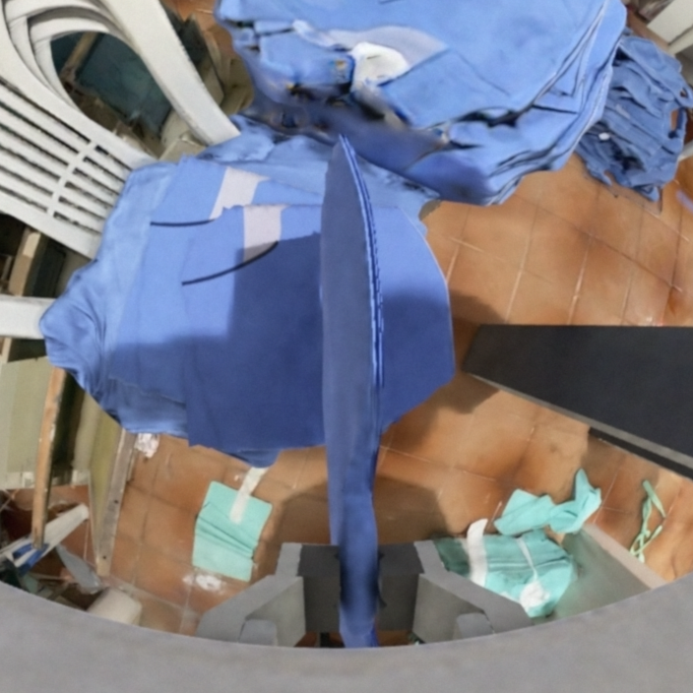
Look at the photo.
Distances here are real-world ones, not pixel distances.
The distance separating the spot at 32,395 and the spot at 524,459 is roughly 53 inches.
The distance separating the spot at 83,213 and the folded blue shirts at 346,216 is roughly 20 inches.
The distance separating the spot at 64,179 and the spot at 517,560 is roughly 53 inches.
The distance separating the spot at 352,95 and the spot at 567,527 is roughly 51 inches.
